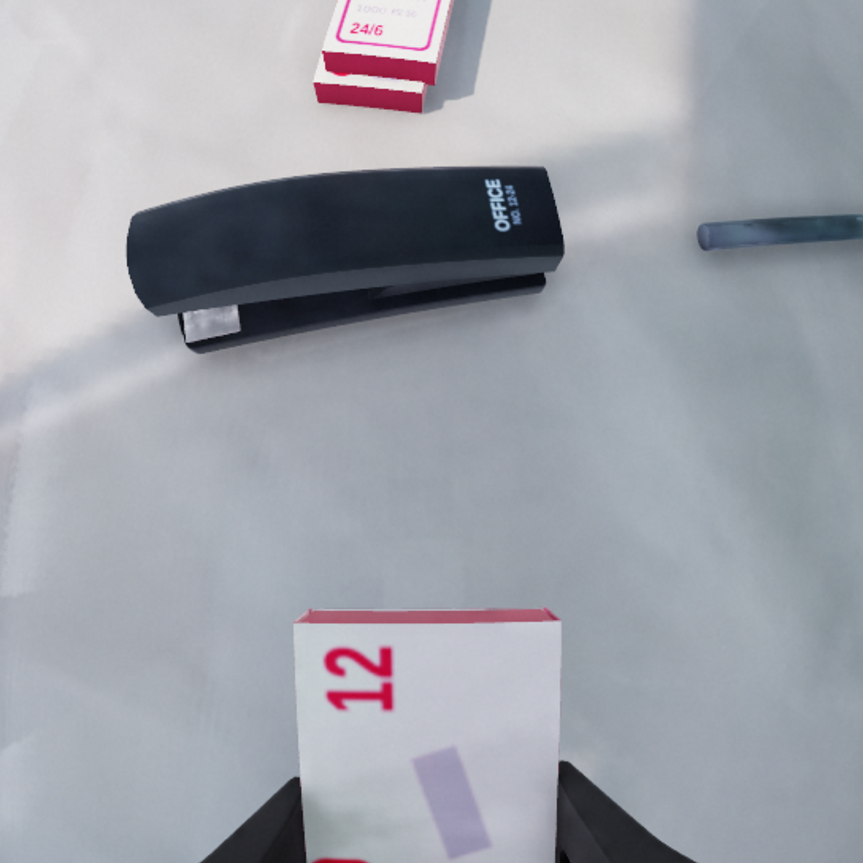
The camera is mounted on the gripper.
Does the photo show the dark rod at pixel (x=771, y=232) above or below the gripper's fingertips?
Above.
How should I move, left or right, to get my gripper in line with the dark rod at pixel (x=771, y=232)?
Right.
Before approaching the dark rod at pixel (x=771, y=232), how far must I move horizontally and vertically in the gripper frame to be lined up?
Right: 0.121 meters and up: 0.100 meters.
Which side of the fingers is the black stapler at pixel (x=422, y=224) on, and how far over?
Left: 0.001 meters.
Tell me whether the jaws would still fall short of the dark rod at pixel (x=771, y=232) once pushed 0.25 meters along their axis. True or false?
False.
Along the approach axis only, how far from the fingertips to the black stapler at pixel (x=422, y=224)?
Roughly 0.101 meters.
